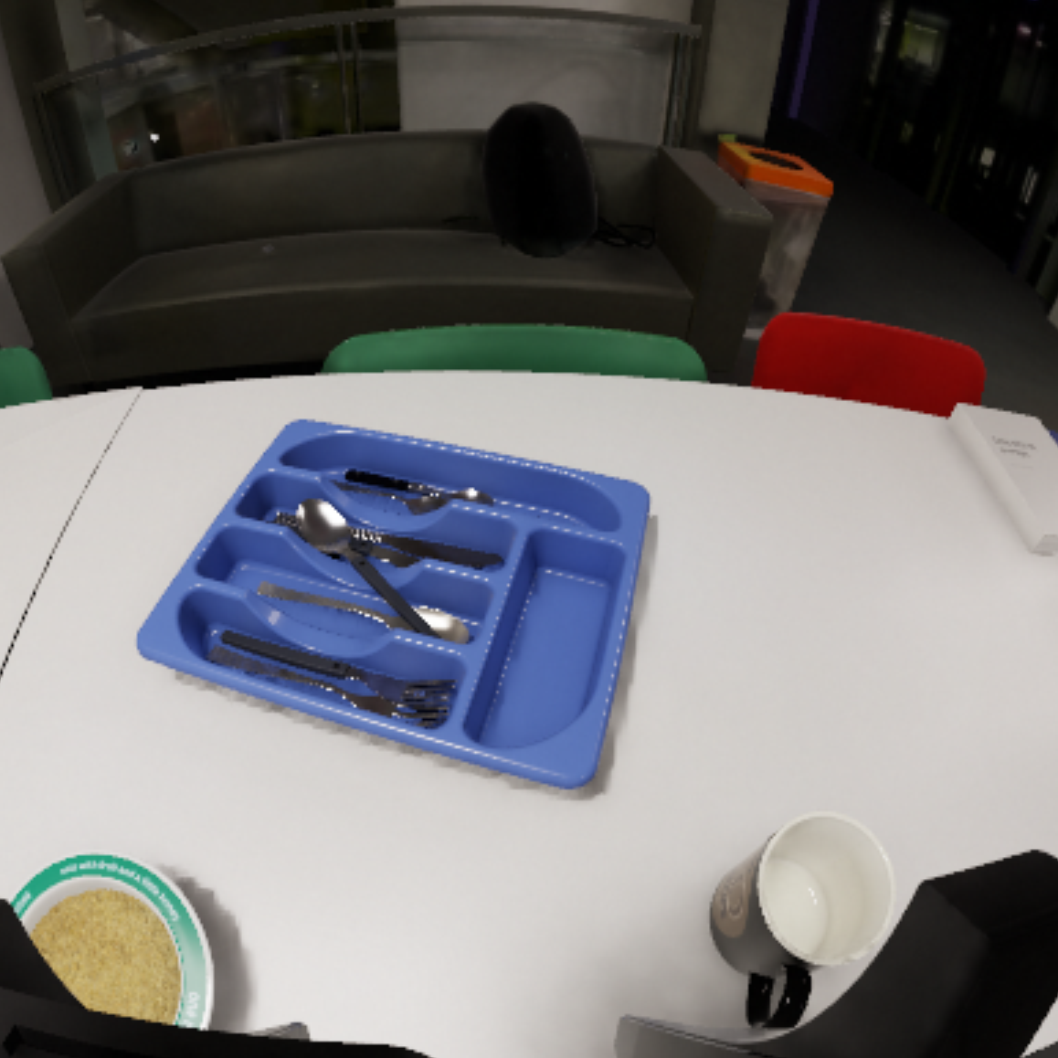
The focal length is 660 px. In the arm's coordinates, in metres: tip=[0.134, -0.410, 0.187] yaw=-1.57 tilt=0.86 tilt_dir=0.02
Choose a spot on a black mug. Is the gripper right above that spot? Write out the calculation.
Black mug: pixel (842, 883)
Going straight down, the gripper lands at: (468, 1034)
Error right in the picture ~ 0.241 m
Error up in the picture ~ 0.065 m
Picture right, in the arm's axes = (cos(yaw), sin(yaw)) = (cos(-1.57), sin(-1.57)) = (0.001, -1.000)
Picture up, in the arm's axes = (-sin(yaw), cos(yaw)) = (1.000, 0.001)
Move = error right * picture right + error up * picture up = 0.241 * (0.001, -1.000) + 0.065 * (1.000, 0.001) = (0.065, -0.241) m
Target = tip + move = (0.134, -0.410) + (0.065, -0.241) = (0.199, -0.651) m
Distance to move = sqrt(0.065**2 + (-0.241)**2) = 0.250 m
Lined up (within 0.02 m)? 0.250 >= 0.02, so no
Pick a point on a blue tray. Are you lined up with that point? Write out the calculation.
Blue tray: pixel (522, 670)
Going straight down, the gripper lands at: (468, 1034)
Error right in the picture ~ 0.046 m
Error up in the picture ~ 0.257 m
Picture right, in the arm's axes = (cos(yaw), sin(yaw)) = (cos(-1.57), sin(-1.57)) = (0.001, -1.000)
Picture up, in the arm's axes = (-sin(yaw), cos(yaw)) = (1.000, 0.001)
Move = error right * picture right + error up * picture up = 0.046 * (0.001, -1.000) + 0.257 * (1.000, 0.001) = (0.257, -0.046) m
Target = tip + move = (0.134, -0.410) + (0.257, -0.046) = (0.391, -0.456) m
Distance to move = sqrt(0.257**2 + (-0.046)**2) = 0.261 m
Lined up (within 0.02 m)? 0.261 >= 0.02, so no
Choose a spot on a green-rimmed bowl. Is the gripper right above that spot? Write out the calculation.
Green-rimmed bowl: pixel (176, 922)
Going straight down, the gripper lands at: (468, 1034)
Error right in the picture ~ -0.171 m
Error up in the picture ~ 0.057 m
Picture right, in the arm's axes = (cos(yaw), sin(yaw)) = (cos(-1.57), sin(-1.57)) = (0.001, -1.000)
Picture up, in the arm's axes = (-sin(yaw), cos(yaw)) = (1.000, 0.001)
Move = error right * picture right + error up * picture up = -0.171 * (0.001, -1.000) + 0.057 * (1.000, 0.001) = (0.057, 0.171) m
Target = tip + move = (0.134, -0.410) + (0.057, 0.171) = (0.191, -0.239) m
Distance to move = sqrt(0.057**2 + 0.171**2) = 0.180 m
Lined up (within 0.02 m)? 0.180 >= 0.02, so no
